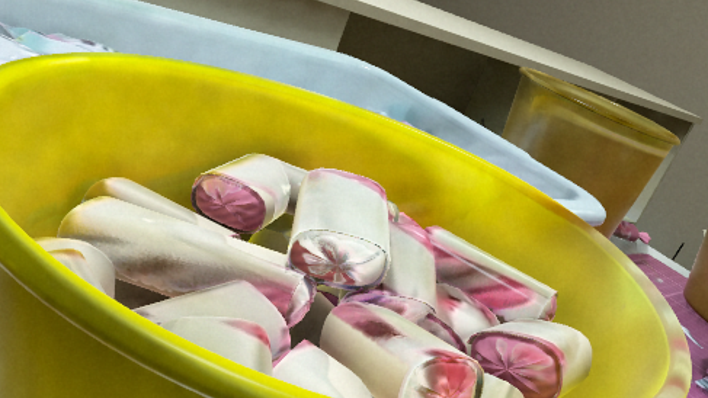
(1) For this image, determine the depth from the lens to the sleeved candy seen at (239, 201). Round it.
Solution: 19 centimetres
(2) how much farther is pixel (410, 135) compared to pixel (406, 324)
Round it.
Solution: 8 centimetres
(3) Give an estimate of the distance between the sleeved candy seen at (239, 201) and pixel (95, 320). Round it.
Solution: 10 centimetres
